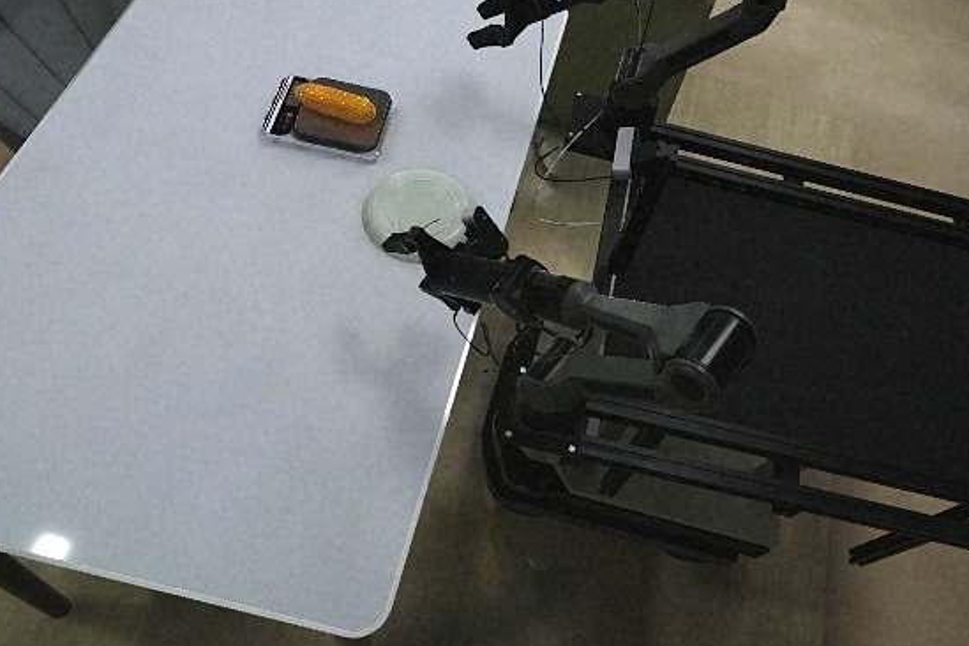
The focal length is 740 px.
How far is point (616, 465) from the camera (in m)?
1.104
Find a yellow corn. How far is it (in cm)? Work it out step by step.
Position in the image: (357, 113)
Edge pixels: (295, 90), (375, 114)
Size in the image = √((375 − 295)² + (114 − 90)²) = 84 px
True size ≈ 13.7 cm
Depth = focal length × true size ÷ size in the image = 740 × 13.7 ÷ 84 = 120.7 cm
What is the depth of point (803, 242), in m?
1.366
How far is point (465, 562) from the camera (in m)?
1.709
